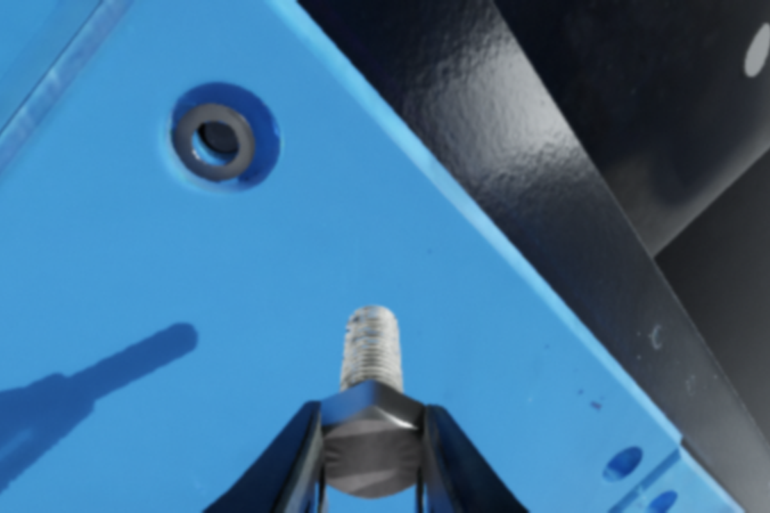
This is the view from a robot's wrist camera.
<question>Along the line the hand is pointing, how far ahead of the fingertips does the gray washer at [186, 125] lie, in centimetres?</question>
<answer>10 centimetres ahead.</answer>
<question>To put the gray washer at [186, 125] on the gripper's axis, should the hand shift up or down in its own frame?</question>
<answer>It's up.</answer>
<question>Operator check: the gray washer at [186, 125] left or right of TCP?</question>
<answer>Should be left.</answer>
